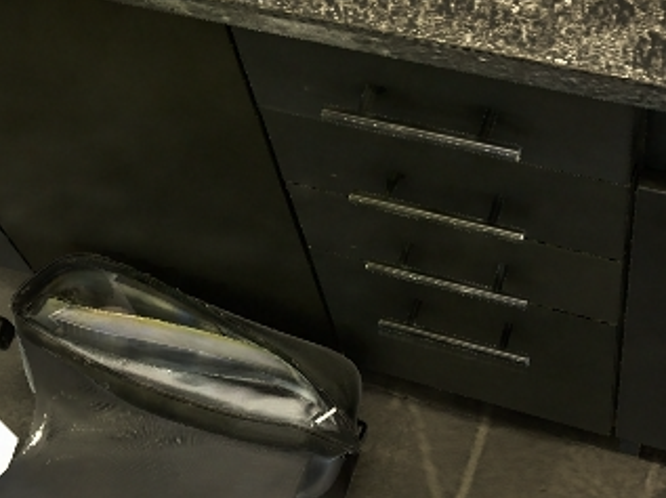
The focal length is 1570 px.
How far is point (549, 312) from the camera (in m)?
1.475
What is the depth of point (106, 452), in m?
1.794
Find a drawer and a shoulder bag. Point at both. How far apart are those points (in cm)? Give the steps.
Drawer: at (414, 179), depth ≈ 131.1 cm
Shoulder bag: at (269, 429), depth ≈ 167.4 cm
Difference in the image plane ≈ 24.5 cm
Depth difference = 167.4 − 131.1 = 36.3 cm
Total distance = √(difference in the image plane² + depth difference²) = √(24.5² + 36.3²) = 43.8 cm
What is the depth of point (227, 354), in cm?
170.8
